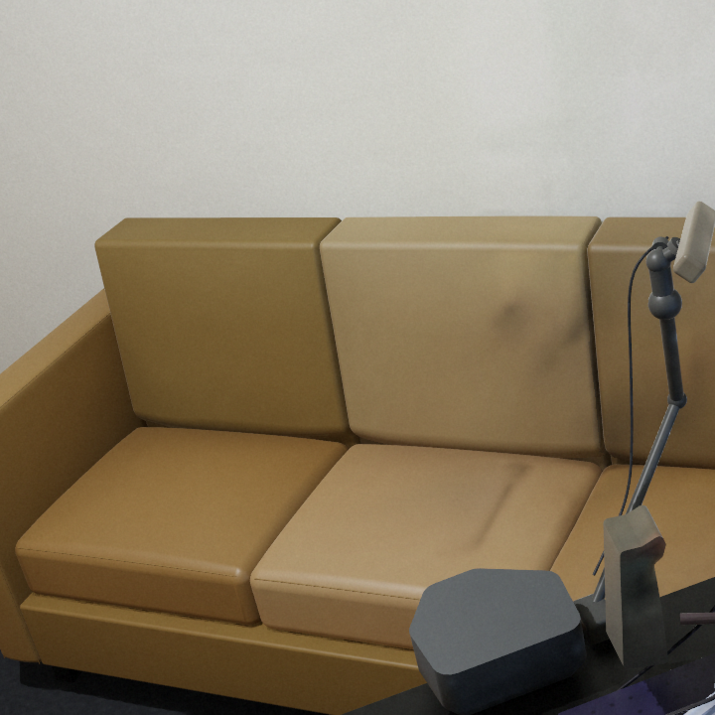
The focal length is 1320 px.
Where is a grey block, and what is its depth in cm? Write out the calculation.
Position in the image: (457, 643)
Opposite edges: (417, 662), (573, 602)
Size in pixels = √((573 - 417)² + (662 - 602)²) = 167 px
Actual size ≈ 21.5 cm
Depth = focal length × actual size / size in pixels = 1320 × 21.5 / 167 = 169.9 cm
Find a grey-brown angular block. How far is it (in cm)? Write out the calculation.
Position in the image: (635, 551)
Opposite edges: (633, 509), (638, 667)
Size in pixels = √((638 - 633)² + (667 - 509)²) = 158 px
Actual size ≈ 18.6 cm
Depth = focal length × actual size / size in pixels = 1320 × 18.6 / 158 = 155.4 cm
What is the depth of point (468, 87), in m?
2.598
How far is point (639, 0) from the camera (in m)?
2.378
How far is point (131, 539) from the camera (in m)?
2.709
